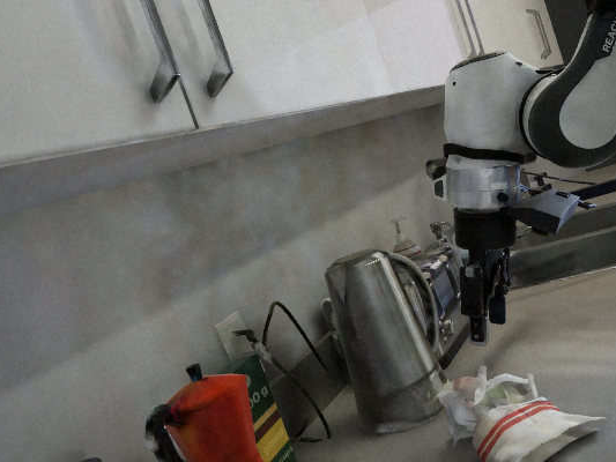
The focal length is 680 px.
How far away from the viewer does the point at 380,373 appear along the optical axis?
1.054 m

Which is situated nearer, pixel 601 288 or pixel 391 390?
pixel 391 390

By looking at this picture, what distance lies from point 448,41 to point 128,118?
3.396 ft

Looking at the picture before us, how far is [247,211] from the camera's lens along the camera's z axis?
125.1 cm

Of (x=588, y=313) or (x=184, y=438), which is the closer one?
(x=184, y=438)

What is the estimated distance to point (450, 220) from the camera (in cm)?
218.2

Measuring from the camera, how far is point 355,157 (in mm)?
1699

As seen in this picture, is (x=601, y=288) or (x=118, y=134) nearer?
(x=118, y=134)

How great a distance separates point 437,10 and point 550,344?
0.719 meters

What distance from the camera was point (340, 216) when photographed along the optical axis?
155.2 centimetres

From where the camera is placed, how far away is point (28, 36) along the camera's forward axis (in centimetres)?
49.0

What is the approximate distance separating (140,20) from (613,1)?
46.2 centimetres

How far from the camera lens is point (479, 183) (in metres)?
0.789

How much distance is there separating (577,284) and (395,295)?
1.965 ft

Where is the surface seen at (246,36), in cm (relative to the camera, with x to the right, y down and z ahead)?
(-6.6, -21.1, 74.2)

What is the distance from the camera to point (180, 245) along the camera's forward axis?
1.076 metres

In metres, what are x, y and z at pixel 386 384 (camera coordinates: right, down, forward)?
(0.122, 0.237, 1.053)
